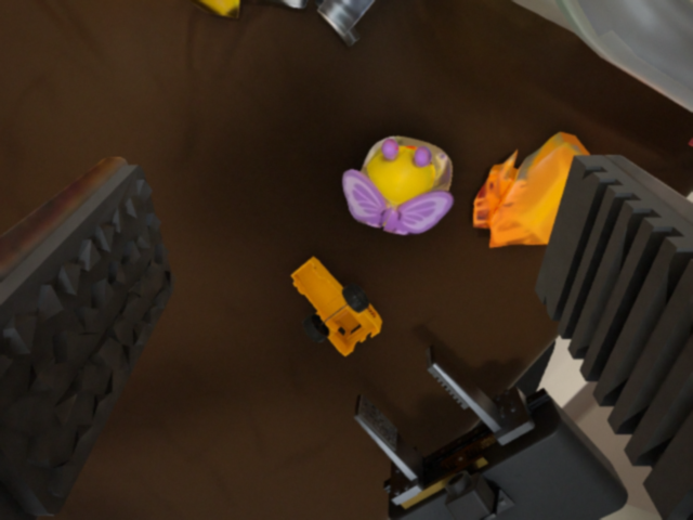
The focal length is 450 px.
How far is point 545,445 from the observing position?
0.283 meters

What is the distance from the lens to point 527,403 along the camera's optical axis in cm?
30.7

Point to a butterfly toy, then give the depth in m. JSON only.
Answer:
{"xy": [415, 200], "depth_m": 0.248}

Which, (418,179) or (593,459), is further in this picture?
(593,459)

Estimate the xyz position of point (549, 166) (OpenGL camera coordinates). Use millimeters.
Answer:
(118, 55, -261)

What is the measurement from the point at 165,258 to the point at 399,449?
29.1cm

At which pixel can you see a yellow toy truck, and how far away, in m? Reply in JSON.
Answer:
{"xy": [340, 304], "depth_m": 0.313}

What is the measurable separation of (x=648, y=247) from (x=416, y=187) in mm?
204

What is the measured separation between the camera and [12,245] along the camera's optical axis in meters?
0.044

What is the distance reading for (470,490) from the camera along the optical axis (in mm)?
270

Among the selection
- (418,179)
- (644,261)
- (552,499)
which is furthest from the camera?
(552,499)

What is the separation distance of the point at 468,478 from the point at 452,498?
0.016m

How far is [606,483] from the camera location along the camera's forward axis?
28.7cm

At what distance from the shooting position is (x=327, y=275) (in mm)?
303

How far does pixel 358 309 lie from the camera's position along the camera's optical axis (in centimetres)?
28.8

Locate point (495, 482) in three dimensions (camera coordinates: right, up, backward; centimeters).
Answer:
(9.9, -14.7, -29.7)

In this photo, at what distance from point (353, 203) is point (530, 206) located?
107 millimetres

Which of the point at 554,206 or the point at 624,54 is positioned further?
the point at 554,206

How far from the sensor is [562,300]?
0.068 metres
